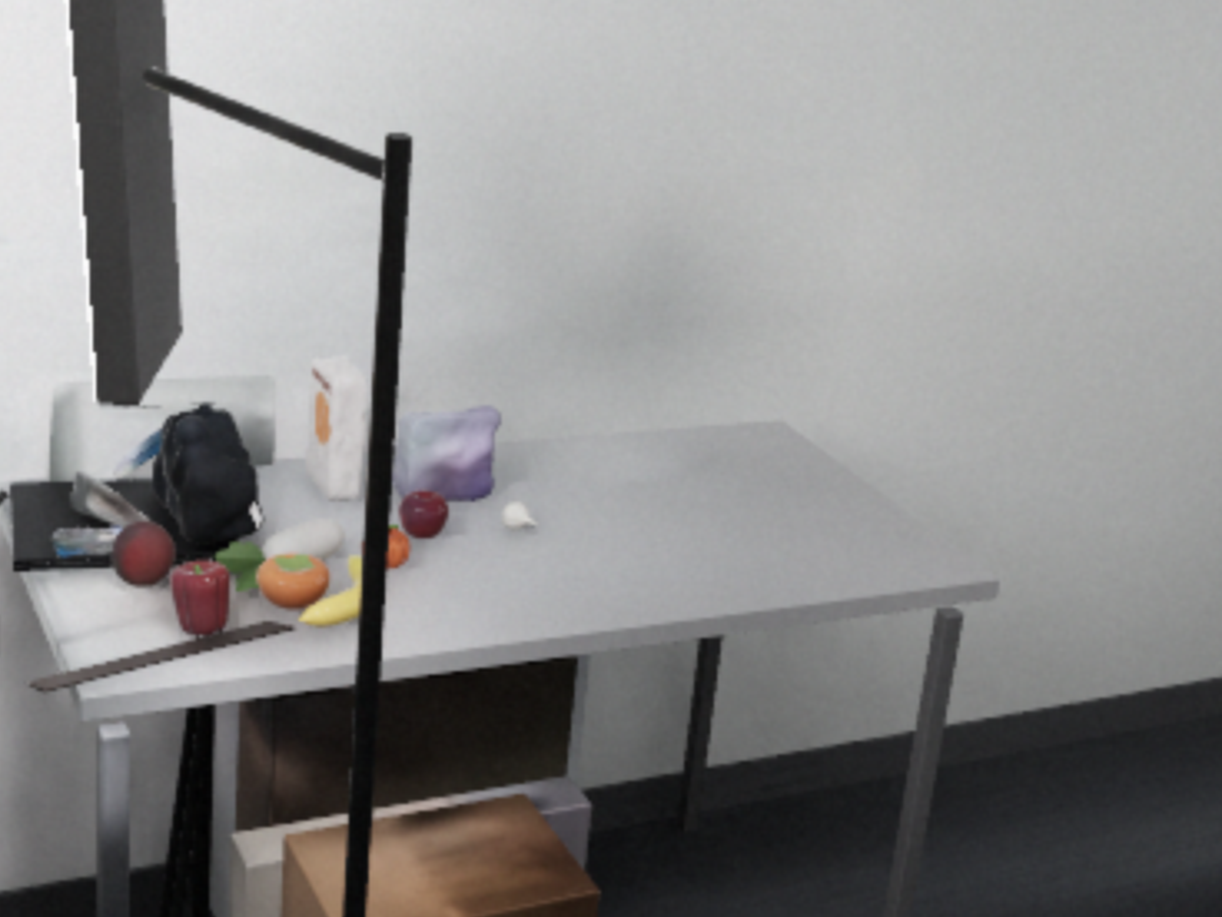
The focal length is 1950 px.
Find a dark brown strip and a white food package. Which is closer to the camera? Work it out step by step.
Dark brown strip: at (41, 682), depth ≈ 207.8 cm
White food package: at (347, 390), depth ≈ 255.7 cm
Compare the depths: 207.8 < 255.7
Closer: dark brown strip
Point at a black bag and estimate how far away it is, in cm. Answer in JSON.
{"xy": [207, 493], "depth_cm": 236.6}
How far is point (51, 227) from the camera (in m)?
2.491
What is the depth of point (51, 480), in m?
2.566
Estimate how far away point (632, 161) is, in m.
2.848
